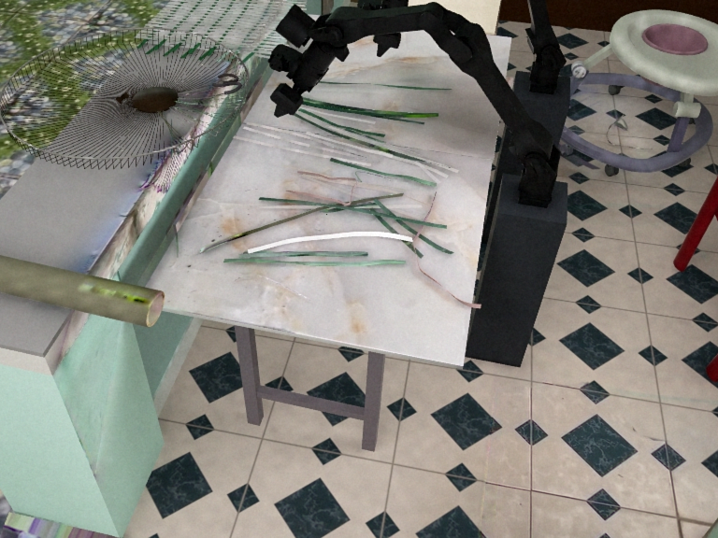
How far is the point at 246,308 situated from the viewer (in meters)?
1.283

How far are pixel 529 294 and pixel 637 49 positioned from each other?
1143 mm

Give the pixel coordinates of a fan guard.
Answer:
(145, 96)

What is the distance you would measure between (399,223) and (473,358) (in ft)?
1.783

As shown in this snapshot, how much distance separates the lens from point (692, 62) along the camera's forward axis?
91.13 inches

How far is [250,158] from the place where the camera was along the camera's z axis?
63.17 inches

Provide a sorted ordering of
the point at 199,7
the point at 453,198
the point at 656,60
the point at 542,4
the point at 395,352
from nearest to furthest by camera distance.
the point at 395,352 → the point at 453,198 → the point at 542,4 → the point at 199,7 → the point at 656,60

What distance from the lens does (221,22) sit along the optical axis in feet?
6.012

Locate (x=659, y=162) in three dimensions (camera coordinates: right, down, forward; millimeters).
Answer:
(979, -349, 2371)

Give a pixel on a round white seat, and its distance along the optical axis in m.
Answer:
(642,43), 2.396 m

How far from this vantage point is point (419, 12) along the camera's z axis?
131.6cm

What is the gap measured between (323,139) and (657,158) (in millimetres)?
1282

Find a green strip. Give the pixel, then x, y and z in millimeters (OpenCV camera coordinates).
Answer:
(251, 260), at (-208, -17, 1356)

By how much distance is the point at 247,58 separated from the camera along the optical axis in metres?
1.696

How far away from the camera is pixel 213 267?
4.443 ft

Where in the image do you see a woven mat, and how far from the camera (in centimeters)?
[208, 29], 179.2 centimeters

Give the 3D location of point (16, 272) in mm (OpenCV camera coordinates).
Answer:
(-524, 5, 1056)

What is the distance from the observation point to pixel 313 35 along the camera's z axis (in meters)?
1.384

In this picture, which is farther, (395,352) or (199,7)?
(199,7)

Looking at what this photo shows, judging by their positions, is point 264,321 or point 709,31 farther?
point 709,31

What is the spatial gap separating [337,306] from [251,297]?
16.1 centimetres

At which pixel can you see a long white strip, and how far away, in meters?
(323, 237), 1.419 meters
